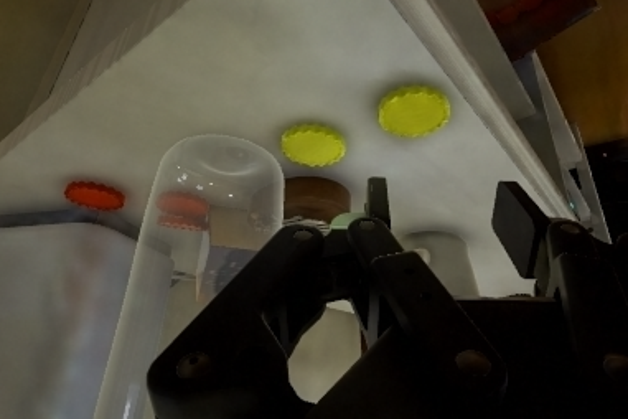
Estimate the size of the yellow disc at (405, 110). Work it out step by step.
Physical size ≈ 3.2 cm
Edge pixels: (377, 110), (449, 110)
Apparent size = 449 − 377 = 72 px
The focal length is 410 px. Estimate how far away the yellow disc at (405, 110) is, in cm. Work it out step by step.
Distance from the camera = focal length × physical size / apparent size = 410 × 3.2 / 72 = 18.2 cm
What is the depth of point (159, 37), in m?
0.149
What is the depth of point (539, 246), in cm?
13.0
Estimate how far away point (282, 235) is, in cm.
11.3
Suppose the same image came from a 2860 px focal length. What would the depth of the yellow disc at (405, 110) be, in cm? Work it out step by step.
Distance from the camera = focal length × physical size / apparent size = 2860 × 3.2 / 72 = 127.1 cm
